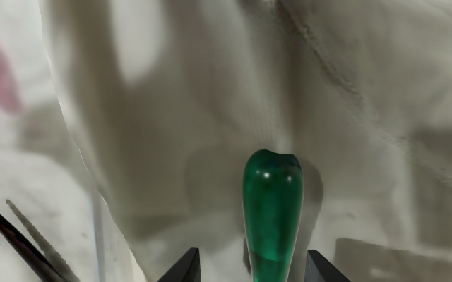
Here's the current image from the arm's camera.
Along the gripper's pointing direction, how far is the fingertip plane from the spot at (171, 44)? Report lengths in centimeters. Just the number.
2
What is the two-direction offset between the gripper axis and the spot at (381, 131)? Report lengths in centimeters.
right: 4 / up: 4
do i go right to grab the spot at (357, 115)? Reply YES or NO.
YES
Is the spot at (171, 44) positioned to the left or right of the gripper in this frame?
left
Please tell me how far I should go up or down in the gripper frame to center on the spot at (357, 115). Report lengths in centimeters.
up: 4
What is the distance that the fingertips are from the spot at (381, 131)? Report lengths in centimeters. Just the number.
6
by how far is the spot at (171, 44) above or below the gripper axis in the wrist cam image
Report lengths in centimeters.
up: 7
